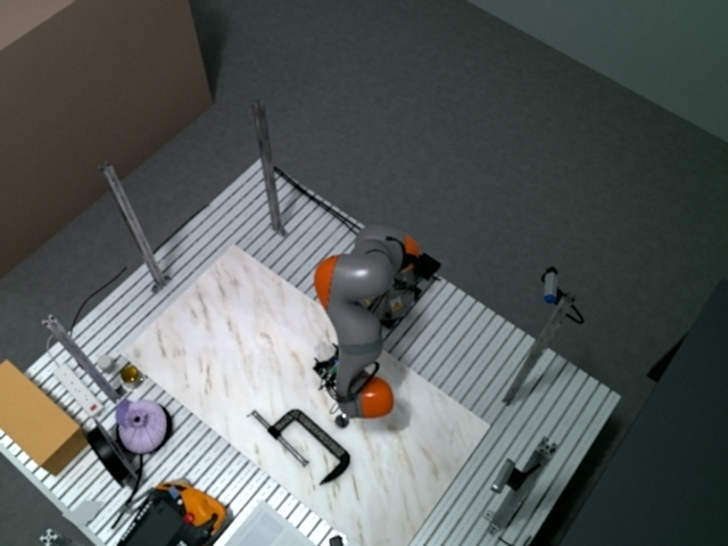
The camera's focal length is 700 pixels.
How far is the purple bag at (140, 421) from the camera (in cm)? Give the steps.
Actual span: about 17.8 cm
Edges: (140, 400), (140, 453)
Apparent span = 453 - 400 = 53 px
Depth = focal length * actual span / apparent span = 700 * 17.8 / 53 = 235.1 cm
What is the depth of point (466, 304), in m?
2.670
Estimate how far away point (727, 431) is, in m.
2.443
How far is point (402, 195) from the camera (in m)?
3.825
